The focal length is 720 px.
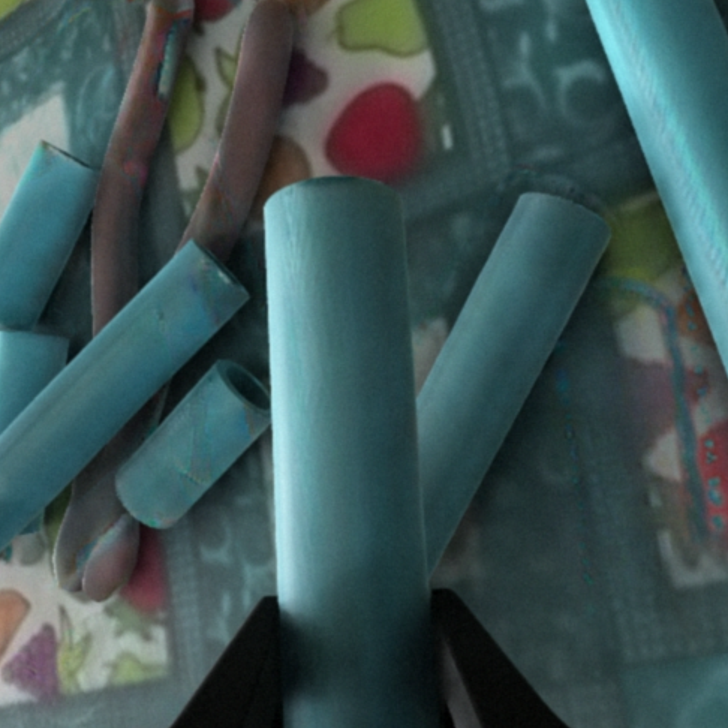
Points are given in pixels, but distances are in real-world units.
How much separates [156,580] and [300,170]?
0.122 meters

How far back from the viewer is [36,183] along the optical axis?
0.675ft

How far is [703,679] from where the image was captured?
14.8cm

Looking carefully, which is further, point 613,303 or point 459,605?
point 613,303

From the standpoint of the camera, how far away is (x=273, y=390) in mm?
101

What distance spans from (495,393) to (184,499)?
0.086 meters

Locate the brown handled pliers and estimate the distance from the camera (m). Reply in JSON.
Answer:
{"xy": [131, 141], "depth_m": 0.210}

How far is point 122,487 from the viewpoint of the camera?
183 millimetres

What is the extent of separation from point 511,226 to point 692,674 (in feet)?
0.328

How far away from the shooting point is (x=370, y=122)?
0.191m

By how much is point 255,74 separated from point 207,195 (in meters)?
0.035

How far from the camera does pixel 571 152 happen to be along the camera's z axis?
0.557ft

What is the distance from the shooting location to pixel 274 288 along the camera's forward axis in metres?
0.101

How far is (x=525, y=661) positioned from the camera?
6.36 inches

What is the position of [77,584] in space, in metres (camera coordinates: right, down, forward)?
(-0.083, 0.064, 0.203)

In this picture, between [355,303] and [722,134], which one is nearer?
[355,303]

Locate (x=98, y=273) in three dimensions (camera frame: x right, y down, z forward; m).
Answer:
(-0.078, -0.027, 0.209)

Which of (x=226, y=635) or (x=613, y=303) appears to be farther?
(x=226, y=635)

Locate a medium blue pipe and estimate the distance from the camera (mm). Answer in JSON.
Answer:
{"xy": [565, 240], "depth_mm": 148}
